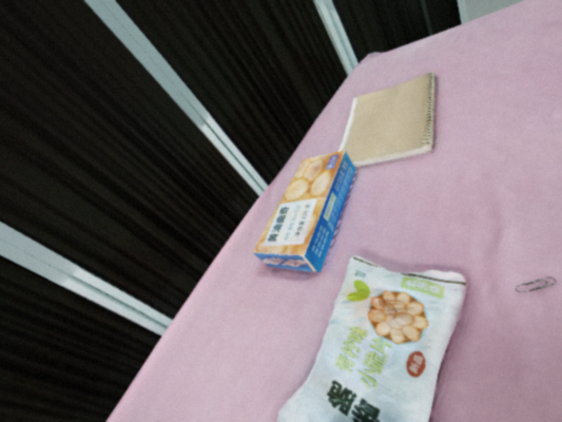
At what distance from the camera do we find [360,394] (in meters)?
0.238

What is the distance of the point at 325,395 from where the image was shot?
0.838 ft

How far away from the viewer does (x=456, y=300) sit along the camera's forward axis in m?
0.256

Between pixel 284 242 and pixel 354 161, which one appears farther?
pixel 354 161

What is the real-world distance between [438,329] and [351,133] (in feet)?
1.292

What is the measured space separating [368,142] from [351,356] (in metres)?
0.359

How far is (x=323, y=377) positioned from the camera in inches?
10.44

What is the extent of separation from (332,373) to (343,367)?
1.3cm

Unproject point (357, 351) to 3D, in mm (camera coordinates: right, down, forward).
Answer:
(71, 130, 256)

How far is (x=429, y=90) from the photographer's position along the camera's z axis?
0.491m

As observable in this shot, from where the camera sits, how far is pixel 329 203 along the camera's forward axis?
15.99 inches

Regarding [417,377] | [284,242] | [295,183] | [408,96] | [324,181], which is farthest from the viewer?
[408,96]

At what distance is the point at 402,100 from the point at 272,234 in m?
0.352

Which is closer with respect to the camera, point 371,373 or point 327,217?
point 371,373

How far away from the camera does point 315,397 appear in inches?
10.12

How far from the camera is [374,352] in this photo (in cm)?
24.6

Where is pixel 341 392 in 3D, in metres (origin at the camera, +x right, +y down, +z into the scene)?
(0.054, 0.164, 0.248)
